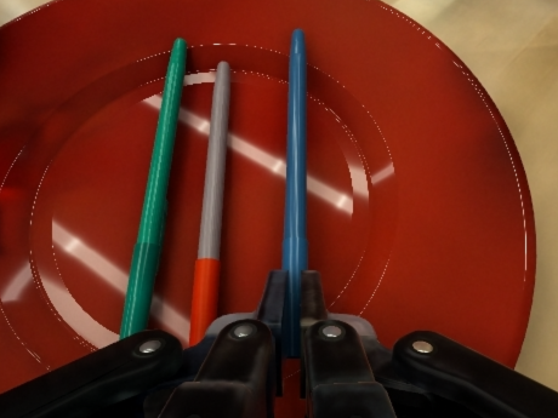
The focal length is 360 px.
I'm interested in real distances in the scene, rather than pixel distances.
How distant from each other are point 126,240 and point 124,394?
0.325 ft

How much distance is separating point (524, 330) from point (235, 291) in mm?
102

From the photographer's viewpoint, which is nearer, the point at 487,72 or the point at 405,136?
the point at 405,136

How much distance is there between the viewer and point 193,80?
195 millimetres

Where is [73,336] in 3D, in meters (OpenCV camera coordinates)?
(-0.076, 0.048, 0.141)

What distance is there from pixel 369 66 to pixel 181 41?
96mm

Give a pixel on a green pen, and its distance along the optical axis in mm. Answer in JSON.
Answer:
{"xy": [151, 209], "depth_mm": 149}

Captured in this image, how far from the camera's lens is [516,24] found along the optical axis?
0.209m

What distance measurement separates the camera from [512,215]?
0.129 meters

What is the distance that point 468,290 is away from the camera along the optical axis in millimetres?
122

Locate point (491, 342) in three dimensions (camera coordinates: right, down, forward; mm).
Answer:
(69, 43, 111)

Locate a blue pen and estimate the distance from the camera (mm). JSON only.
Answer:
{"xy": [299, 175], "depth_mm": 138}

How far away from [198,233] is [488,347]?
0.381 ft

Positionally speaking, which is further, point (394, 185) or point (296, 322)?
point (394, 185)

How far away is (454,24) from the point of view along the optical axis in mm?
211

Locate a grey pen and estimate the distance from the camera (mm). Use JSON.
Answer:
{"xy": [214, 239], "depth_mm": 144}

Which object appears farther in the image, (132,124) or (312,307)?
(132,124)

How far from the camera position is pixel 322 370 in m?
0.065

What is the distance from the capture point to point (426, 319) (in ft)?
0.399

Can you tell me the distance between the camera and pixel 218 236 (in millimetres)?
147
